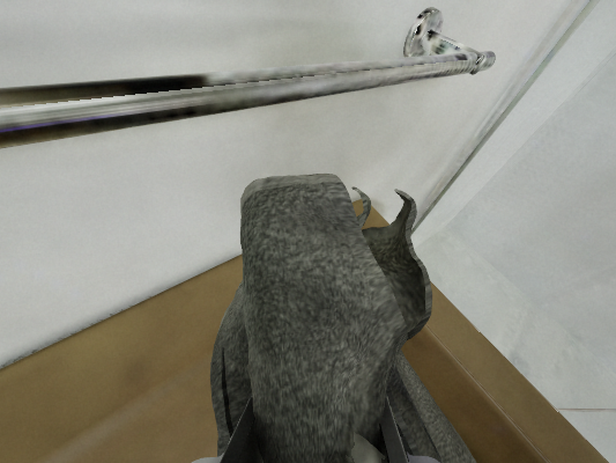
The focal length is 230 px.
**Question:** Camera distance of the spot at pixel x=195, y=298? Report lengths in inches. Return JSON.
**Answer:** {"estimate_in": 12.4}

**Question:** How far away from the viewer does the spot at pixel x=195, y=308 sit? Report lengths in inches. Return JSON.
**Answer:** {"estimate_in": 12.1}

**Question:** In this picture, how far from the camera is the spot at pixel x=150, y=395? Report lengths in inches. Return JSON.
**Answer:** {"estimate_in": 10.0}

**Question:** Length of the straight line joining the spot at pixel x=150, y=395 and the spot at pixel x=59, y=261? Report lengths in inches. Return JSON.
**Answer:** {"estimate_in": 6.1}

